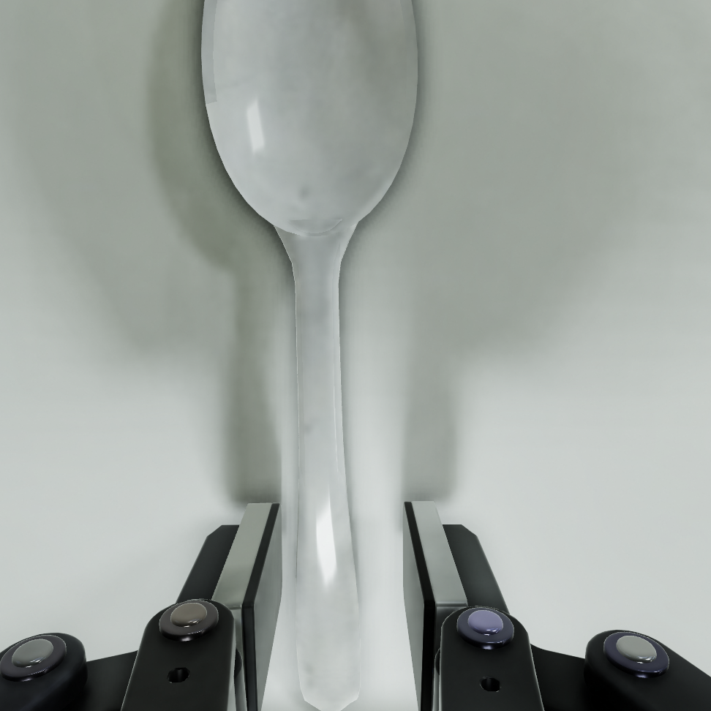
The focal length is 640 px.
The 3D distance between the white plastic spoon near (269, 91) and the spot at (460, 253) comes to 4.7 centimeters.
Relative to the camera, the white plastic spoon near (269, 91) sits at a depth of 11.7 centimeters.
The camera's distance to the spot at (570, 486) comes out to 14.0 centimeters.
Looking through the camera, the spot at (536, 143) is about 12.3 centimeters away.
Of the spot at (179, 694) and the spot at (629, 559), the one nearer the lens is the spot at (179, 694).
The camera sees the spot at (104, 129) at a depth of 12.1 centimeters.
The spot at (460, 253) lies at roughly 12.7 centimeters from the camera.
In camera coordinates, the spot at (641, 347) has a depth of 13.3 centimeters.
